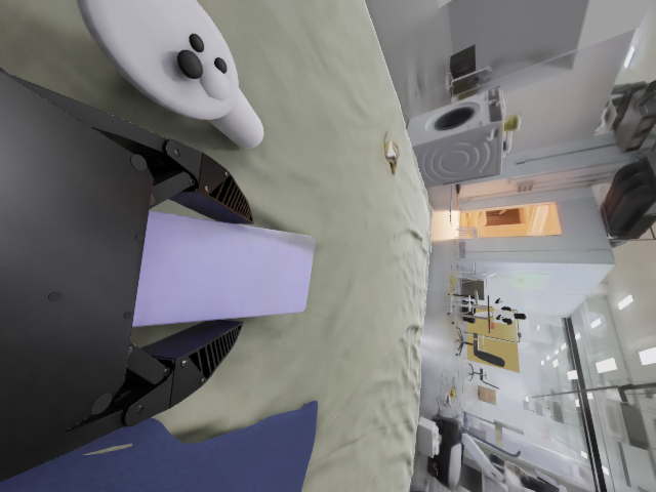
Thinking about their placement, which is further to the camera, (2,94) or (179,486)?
(179,486)

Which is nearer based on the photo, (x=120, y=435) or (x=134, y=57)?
(x=134, y=57)

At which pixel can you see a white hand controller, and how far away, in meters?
[172, 69], 0.123 meters

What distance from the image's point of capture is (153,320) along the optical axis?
0.122 meters

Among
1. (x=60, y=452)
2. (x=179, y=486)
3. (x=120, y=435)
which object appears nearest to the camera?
(x=60, y=452)

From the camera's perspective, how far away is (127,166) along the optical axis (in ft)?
0.210

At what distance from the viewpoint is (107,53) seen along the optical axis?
0.345 feet

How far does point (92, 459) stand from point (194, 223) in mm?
153

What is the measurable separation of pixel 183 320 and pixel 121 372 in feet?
0.252

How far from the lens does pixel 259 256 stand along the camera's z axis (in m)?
0.181

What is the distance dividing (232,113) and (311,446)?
0.390m

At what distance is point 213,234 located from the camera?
15.0cm

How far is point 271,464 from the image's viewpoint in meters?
0.235

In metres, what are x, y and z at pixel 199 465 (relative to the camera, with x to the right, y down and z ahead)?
(-0.106, 0.181, 0.175)

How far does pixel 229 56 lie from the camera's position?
142 mm

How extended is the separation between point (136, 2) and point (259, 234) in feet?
0.455

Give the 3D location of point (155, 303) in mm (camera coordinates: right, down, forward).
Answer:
(-100, 34, 123)

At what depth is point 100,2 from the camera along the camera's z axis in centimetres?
9.7
